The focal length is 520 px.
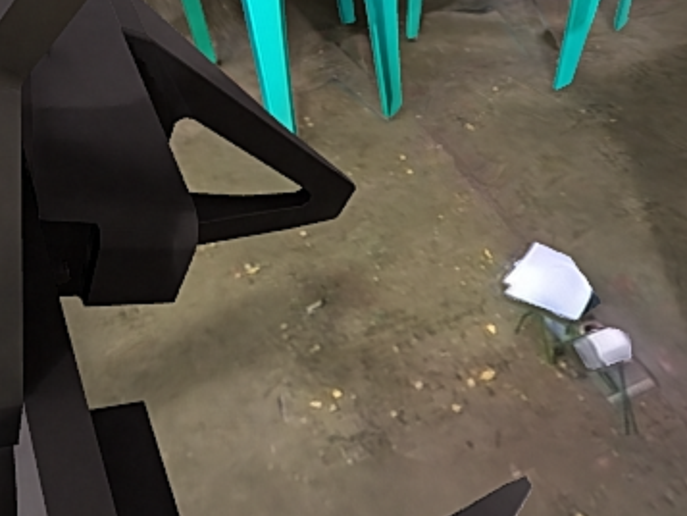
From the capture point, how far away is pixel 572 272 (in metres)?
0.749

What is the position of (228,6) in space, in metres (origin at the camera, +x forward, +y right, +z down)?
(1.598, -0.303, -0.656)

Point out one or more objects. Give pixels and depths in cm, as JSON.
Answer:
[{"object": "small white scrap", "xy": [603, 341], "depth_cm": 68.3}, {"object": "white paper scrap", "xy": [530, 282], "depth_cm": 77.7}]

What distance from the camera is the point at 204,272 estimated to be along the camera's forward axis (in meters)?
0.920

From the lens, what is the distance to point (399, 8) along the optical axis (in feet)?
4.881

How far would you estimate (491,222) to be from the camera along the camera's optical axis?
91.9 cm

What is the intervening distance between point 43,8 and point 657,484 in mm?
739

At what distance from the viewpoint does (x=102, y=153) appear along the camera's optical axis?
0.086 metres

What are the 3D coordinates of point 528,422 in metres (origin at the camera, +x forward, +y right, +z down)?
(0.656, 0.252, 0.227)

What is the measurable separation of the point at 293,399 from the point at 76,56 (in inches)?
26.35

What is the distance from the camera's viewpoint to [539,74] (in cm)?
121.0

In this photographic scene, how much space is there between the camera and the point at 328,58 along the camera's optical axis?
4.453 ft

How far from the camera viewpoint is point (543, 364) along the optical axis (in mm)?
713

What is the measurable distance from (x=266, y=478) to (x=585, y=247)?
2.042 ft
